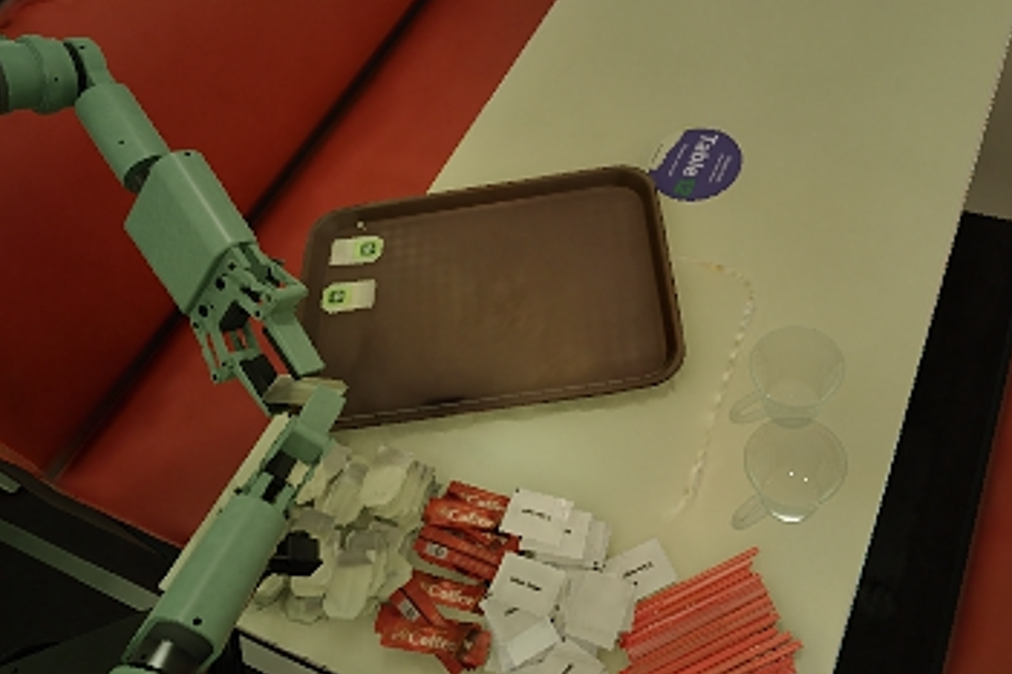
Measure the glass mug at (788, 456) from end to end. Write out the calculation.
Actual span ~ 9.2 cm
Endpoints: (788, 417), (788, 524)
Span in the image = 524 - 417 = 107 px
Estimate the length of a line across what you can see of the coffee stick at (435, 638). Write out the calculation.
Actual span ~ 9.3 cm
Endpoints: (383, 628), (486, 648)
Span in the image = sqrt((486 - 383)**2 + (648 - 628)**2) = 105 px
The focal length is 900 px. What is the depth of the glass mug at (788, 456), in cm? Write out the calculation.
Depth = focal length * actual span / span in the image = 900 * 9.2 / 107 = 77.4 cm
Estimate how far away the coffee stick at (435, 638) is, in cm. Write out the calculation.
Depth = focal length * actual span / span in the image = 900 * 9.3 / 105 = 79.7 cm
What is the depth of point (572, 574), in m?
0.79
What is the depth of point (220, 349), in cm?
71.0
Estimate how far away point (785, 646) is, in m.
0.74
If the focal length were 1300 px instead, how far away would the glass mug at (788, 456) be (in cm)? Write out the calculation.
Depth = focal length * actual span / span in the image = 1300 * 9.2 / 107 = 111.8 cm
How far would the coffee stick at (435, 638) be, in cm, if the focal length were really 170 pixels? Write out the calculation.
Depth = focal length * actual span / span in the image = 170 * 9.3 / 105 = 15.1 cm
